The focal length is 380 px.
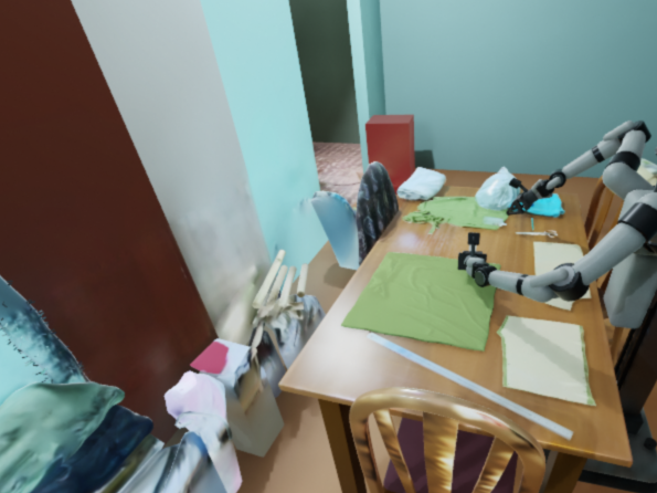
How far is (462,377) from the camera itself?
3.169ft

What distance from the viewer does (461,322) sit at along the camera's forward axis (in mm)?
1155

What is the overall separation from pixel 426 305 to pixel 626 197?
0.700 m

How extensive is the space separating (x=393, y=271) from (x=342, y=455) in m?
0.699

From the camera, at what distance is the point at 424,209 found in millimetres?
1944

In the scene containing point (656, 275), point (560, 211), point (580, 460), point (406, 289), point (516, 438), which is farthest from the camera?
point (560, 211)

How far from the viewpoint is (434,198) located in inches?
80.68

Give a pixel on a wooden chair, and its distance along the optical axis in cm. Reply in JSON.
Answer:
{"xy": [451, 465], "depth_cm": 73.6}

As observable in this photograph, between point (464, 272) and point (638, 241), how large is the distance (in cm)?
63.3

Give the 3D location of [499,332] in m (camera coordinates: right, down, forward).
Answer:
(0.551, 0.267, 1.088)

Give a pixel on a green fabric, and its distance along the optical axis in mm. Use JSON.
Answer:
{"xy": [458, 206], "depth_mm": 1925}

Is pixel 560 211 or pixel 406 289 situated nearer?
pixel 406 289

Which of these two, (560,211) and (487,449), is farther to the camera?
(560,211)

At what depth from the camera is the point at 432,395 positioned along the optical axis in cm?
63.7

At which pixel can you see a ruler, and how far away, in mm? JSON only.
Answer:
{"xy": [521, 412], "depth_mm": 832}

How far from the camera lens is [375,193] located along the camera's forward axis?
71.49 inches

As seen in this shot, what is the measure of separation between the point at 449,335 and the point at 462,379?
6.92 inches

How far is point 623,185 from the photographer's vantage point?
1.071 m

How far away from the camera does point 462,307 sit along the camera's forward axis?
1.217 metres

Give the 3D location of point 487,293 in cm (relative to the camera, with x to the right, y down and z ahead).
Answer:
(58.4, 16.7, 126.1)
